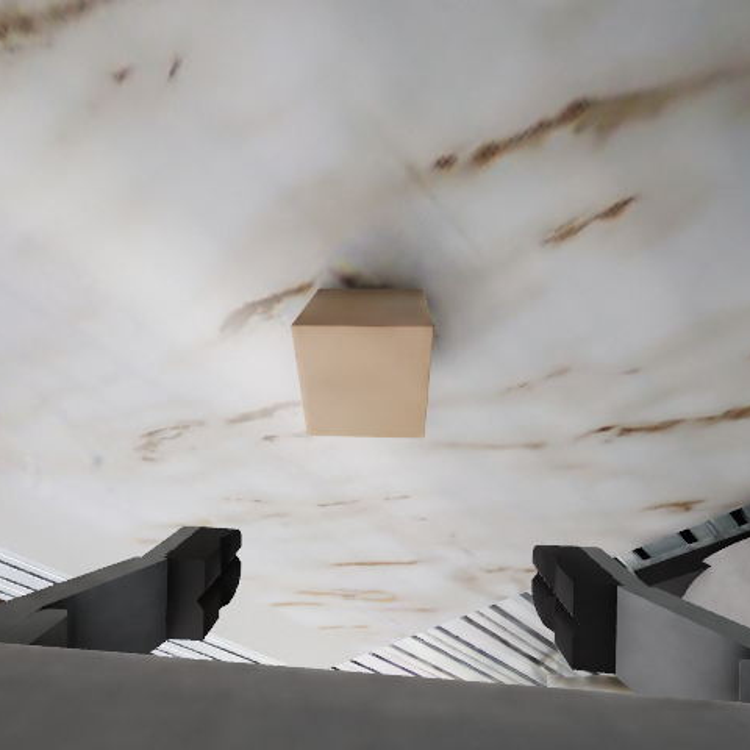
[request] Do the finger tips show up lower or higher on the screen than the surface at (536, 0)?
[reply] lower
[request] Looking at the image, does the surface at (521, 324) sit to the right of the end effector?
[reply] yes
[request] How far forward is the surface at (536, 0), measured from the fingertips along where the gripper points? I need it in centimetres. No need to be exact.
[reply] 4 centimetres
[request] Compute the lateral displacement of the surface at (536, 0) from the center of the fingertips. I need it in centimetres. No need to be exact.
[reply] 6 centimetres to the right
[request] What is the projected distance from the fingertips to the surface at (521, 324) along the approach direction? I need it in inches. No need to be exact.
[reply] 4 inches
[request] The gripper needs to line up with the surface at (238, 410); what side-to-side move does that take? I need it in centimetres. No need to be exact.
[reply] 11 centimetres to the left
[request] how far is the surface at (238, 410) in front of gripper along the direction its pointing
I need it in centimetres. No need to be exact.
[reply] 14 centimetres
